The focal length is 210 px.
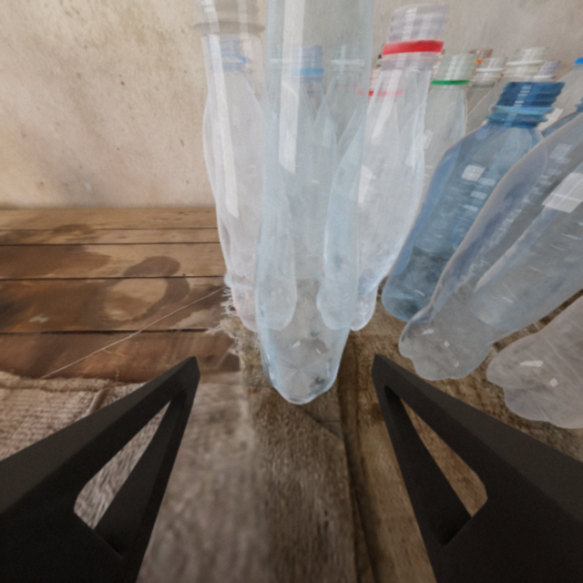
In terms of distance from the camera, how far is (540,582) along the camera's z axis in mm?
40

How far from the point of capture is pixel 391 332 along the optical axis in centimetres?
24.0

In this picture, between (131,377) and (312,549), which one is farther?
(131,377)

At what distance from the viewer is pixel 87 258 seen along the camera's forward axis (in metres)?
0.345

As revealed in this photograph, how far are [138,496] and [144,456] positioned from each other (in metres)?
0.011

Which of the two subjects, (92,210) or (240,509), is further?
(92,210)

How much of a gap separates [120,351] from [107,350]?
0.047 feet

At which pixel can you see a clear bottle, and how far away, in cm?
(480,290), 12.6 cm

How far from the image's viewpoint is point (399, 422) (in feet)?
0.292

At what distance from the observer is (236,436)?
0.168m

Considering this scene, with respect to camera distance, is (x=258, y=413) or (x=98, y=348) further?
(x=98, y=348)

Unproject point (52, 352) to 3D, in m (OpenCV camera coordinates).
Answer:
(-0.255, 0.066, 0.225)

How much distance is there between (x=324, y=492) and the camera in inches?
5.71

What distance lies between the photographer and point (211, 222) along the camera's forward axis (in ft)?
1.408

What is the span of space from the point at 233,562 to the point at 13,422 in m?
0.211

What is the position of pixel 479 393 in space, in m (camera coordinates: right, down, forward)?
(0.172, 0.093, 0.193)

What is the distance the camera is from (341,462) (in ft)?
0.513

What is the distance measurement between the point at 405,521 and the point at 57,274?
0.493m
